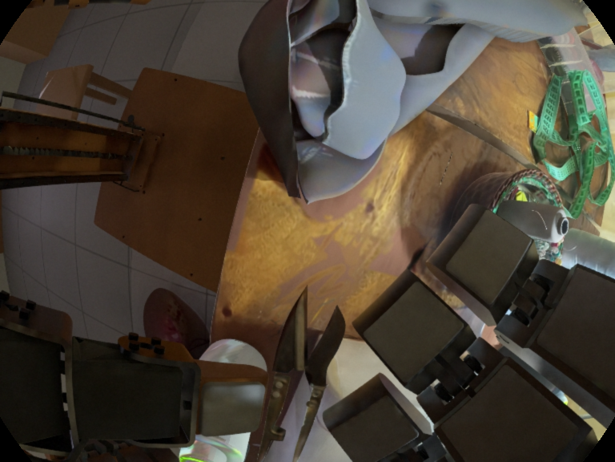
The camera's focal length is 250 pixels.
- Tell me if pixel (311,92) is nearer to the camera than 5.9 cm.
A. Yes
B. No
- B.
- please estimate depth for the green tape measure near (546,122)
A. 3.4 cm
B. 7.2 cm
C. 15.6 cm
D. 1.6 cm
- C.
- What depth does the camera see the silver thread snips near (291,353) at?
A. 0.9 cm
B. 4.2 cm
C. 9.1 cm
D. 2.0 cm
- C.
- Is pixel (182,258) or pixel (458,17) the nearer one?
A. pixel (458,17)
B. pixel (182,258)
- A.
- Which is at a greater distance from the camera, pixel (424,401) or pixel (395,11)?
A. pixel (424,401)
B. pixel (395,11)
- B.
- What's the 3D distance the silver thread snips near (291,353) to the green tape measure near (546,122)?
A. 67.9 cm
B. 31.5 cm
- B.
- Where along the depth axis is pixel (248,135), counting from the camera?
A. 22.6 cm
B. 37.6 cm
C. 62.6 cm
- C.
